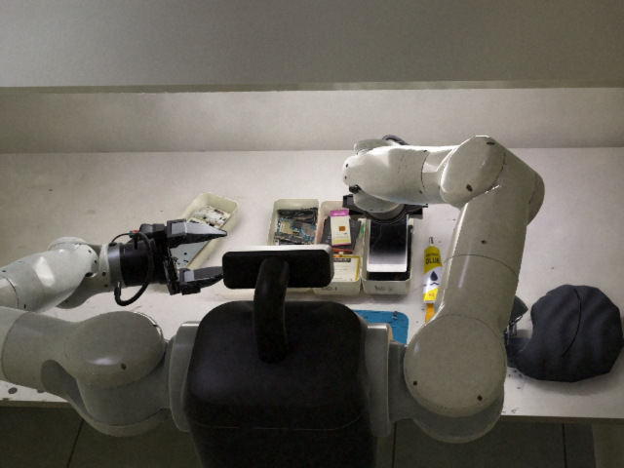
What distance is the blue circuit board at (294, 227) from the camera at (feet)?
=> ~6 feet.
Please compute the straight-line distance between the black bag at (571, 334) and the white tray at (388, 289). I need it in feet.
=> ~1 foot.
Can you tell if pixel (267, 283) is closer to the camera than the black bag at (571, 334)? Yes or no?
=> Yes.
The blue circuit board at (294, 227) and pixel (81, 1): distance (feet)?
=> ~2 feet.
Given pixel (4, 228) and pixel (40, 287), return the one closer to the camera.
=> Pixel (40, 287).
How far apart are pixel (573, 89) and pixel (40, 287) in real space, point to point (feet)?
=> ~3 feet.
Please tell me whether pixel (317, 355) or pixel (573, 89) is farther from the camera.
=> Pixel (573, 89).
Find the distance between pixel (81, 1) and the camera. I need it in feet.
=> ~6 feet.
